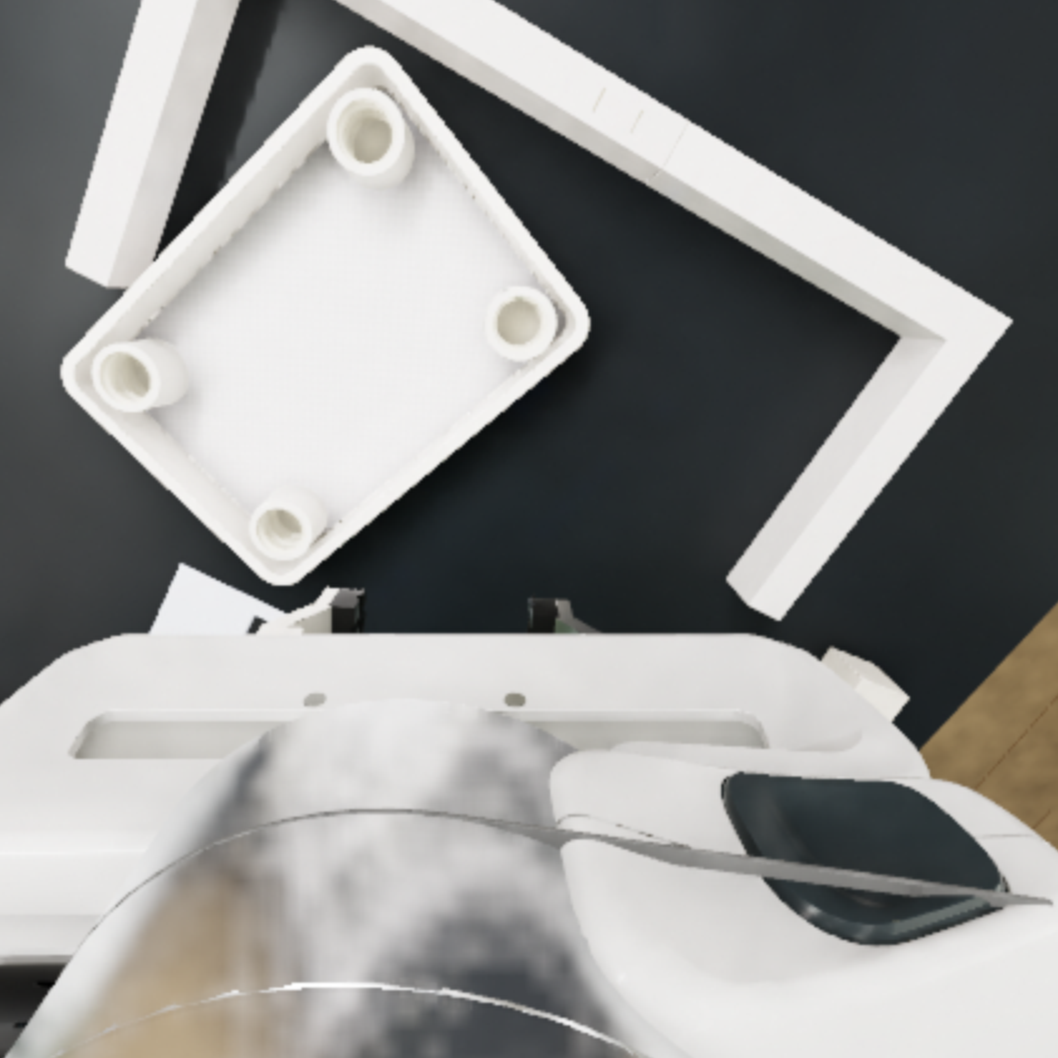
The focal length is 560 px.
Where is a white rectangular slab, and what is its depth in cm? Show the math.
Location: (355, 242)
Opposite edges: (172, 492), (486, 178)
Apparent span = sqrt((486 - 172)^2 + (492 - 178)^2) = 444 px
Real span ≈ 21.0 cm
Depth = focal length * real span / apparent span = 560 * 21.0 / 444 = 26.5 cm
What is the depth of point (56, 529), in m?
0.32
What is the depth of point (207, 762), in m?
0.11
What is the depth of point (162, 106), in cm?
23.2
